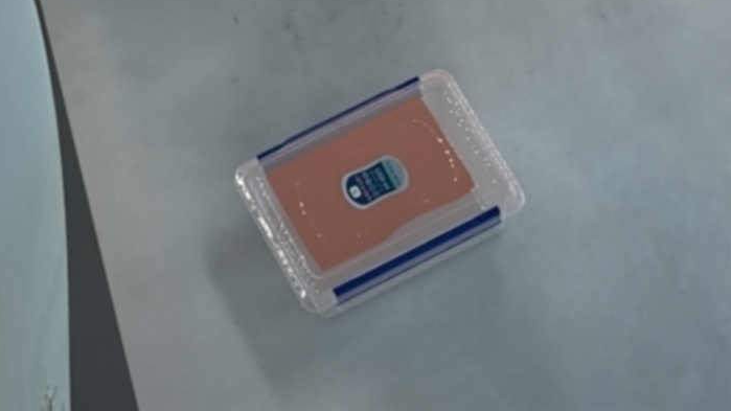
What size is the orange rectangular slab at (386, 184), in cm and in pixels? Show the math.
True span ~ 20.3 cm
Edge pixels: (268, 244), (487, 133)
Apparent span = sqrt((487 - 268)**2 + (244 - 133)**2) = 246 px
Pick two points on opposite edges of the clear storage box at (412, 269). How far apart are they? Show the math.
True span ~ 17.1 cm
Edge pixels: (322, 315), (503, 224)
Apparent span = sqrt((503 - 322)**2 + (315 - 224)**2) = 203 px
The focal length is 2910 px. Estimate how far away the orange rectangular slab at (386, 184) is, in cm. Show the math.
Depth = focal length * true span / apparent span = 2910 * 20.3 / 246 = 240.1 cm
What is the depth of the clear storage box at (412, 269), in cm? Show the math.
Depth = focal length * true span / apparent span = 2910 * 17.1 / 203 = 245.1 cm
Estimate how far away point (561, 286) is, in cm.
241.8
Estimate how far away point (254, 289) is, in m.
2.435
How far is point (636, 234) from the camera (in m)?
2.437
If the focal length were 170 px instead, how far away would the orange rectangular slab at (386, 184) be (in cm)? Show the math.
Depth = focal length * true span / apparent span = 170 * 20.3 / 246 = 14.0 cm
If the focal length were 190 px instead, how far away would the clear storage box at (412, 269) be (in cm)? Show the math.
Depth = focal length * true span / apparent span = 190 * 17.1 / 203 = 16.0 cm
